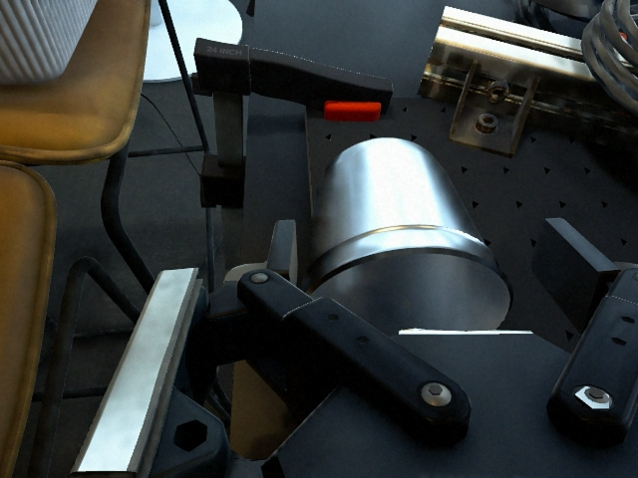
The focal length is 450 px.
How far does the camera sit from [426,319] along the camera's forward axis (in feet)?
0.647

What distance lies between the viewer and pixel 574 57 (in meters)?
0.273

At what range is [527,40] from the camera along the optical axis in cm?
26.8

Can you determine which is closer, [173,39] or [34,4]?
[34,4]

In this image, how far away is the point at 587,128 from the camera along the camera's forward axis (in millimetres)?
275

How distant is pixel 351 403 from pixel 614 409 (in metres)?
0.042

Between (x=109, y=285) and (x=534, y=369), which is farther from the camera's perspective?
(x=109, y=285)

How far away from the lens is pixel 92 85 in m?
0.292

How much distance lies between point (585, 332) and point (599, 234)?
18.2cm

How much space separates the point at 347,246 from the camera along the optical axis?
0.148 metres

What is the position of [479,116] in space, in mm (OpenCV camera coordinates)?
(98, -75, 275)

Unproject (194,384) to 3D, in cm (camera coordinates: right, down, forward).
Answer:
(-3.2, 3.7, 11.4)

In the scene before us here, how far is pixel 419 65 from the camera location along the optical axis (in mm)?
327

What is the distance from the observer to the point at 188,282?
109 mm

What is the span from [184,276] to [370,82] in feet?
0.636

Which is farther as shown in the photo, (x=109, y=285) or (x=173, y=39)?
(x=173, y=39)

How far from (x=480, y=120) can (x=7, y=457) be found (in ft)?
0.994
